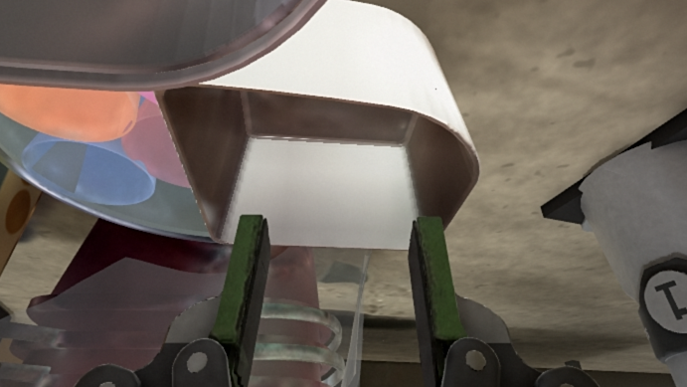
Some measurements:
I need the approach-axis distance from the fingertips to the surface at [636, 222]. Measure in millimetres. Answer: About 115 mm along the axis.
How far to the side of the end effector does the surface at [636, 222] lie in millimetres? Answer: Something like 227 mm right.
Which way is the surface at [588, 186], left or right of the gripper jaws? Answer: Should be right.
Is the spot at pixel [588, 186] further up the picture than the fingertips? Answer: Yes.
